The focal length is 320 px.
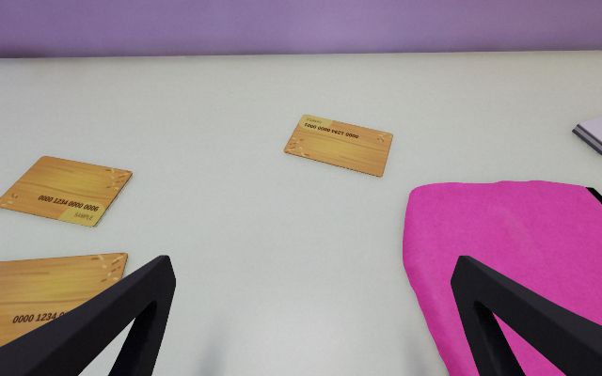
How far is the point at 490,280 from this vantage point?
0.09m

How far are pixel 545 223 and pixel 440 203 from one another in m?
0.07

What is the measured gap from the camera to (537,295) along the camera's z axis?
0.08 m

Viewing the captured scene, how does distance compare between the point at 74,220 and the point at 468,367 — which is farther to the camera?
the point at 74,220

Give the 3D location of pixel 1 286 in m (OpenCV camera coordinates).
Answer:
(-0.191, 0.063, 0.202)

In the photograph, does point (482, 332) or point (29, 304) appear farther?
point (29, 304)

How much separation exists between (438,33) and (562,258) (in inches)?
10.65

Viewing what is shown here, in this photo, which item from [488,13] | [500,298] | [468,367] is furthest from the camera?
[488,13]

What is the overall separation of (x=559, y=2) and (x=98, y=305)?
0.46m

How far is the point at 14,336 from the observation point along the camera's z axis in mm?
183

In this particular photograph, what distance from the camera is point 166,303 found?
106 millimetres

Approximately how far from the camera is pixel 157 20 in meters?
0.33

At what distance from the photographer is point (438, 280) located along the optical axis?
195 mm

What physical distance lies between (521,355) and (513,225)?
0.284ft

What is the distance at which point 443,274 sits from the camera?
0.647 ft

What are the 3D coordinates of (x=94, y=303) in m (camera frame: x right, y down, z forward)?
(-0.050, 0.028, 0.077)

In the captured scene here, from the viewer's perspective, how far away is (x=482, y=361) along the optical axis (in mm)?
95

